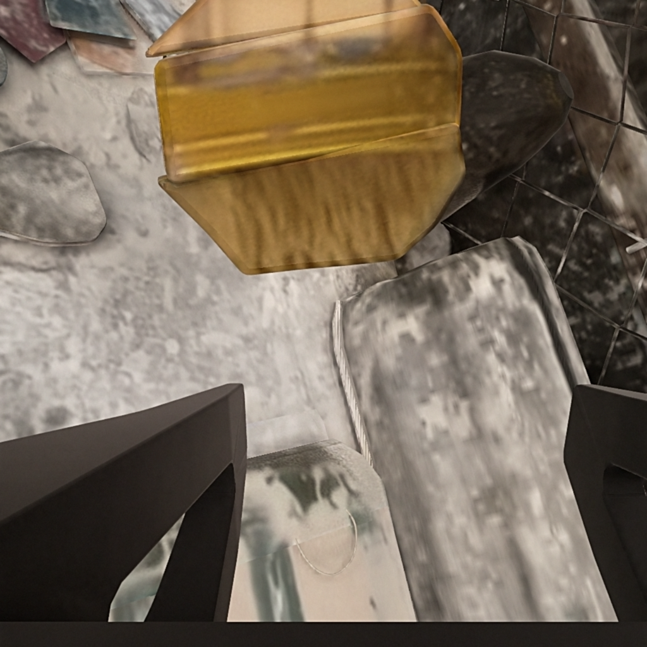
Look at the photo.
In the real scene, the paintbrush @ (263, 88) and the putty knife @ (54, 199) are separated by 19.0 cm, point to point.
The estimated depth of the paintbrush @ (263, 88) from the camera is 20.0 cm.
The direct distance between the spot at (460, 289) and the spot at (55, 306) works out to 22.5 cm.
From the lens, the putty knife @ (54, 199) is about 34.5 cm away.
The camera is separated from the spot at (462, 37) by 80.3 cm.
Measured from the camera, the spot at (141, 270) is 36.8 cm away.
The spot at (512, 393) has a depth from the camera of 37.5 cm.
